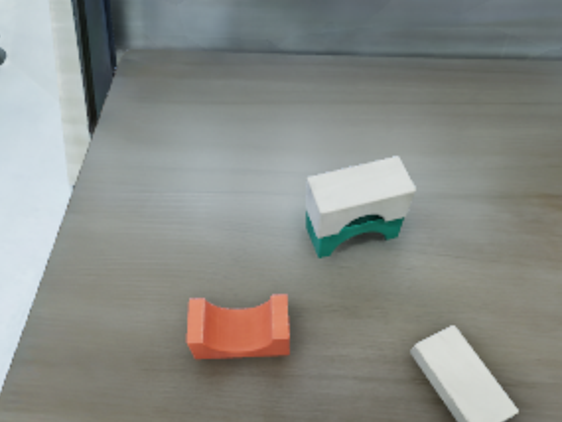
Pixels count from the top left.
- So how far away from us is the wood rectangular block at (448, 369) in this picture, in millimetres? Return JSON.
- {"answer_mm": 276}
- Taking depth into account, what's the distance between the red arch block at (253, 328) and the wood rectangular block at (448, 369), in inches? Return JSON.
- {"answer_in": 4.7}
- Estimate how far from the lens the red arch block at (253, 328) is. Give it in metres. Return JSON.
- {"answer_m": 0.298}
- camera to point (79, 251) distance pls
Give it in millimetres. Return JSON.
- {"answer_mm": 351}
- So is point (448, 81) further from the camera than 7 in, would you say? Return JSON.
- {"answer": true}
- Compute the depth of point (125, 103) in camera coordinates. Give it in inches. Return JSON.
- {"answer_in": 17.5}
